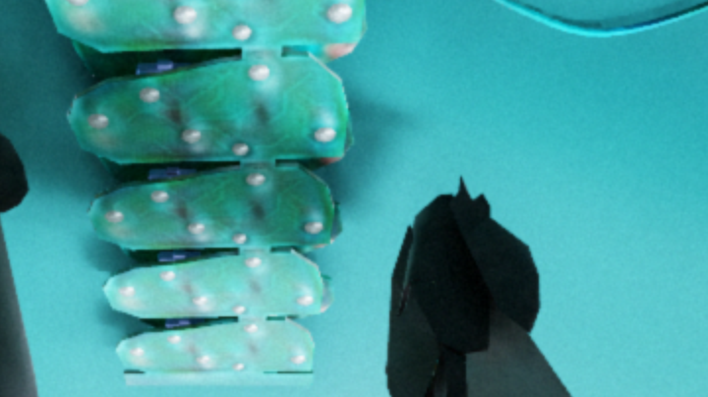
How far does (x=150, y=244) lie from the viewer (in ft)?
0.433

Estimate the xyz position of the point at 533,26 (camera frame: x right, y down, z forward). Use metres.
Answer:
(0.024, -0.023, 0.119)

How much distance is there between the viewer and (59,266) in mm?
149

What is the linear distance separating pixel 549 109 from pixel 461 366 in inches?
1.83

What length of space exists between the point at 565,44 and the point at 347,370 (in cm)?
9.4

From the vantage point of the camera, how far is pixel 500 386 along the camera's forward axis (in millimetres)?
101

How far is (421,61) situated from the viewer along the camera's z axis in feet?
0.397

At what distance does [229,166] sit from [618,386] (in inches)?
4.69

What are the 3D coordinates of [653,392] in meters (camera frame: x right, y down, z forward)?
(0.067, 0.044, 0.206)

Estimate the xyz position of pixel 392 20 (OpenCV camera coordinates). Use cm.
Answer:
(0.5, -2.4, 11.5)

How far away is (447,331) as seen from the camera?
0.348ft

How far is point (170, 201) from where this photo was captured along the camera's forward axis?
0.408ft

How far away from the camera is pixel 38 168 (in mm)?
128

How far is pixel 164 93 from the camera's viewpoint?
108mm

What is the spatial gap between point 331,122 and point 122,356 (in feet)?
0.238

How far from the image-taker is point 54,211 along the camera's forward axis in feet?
0.448
